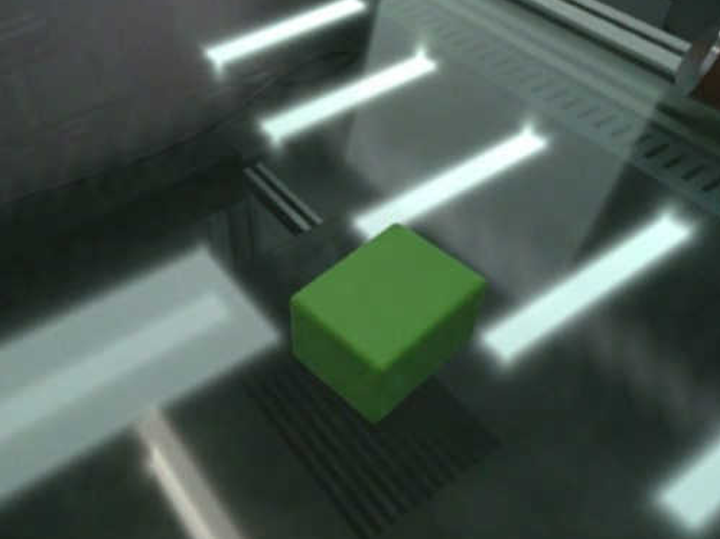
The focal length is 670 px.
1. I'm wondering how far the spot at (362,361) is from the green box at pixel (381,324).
1.5 cm
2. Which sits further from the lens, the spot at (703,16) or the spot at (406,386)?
That's the spot at (703,16).
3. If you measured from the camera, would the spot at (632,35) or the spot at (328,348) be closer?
The spot at (328,348) is in front.
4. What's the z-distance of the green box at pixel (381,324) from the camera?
Roughly 22.8 cm from the viewpoint.
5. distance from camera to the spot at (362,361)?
The spot at (362,361) sits about 22.0 cm away.
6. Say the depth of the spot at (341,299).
Looks like 23.5 cm.
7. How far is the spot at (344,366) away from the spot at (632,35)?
It comes to 33.5 cm.
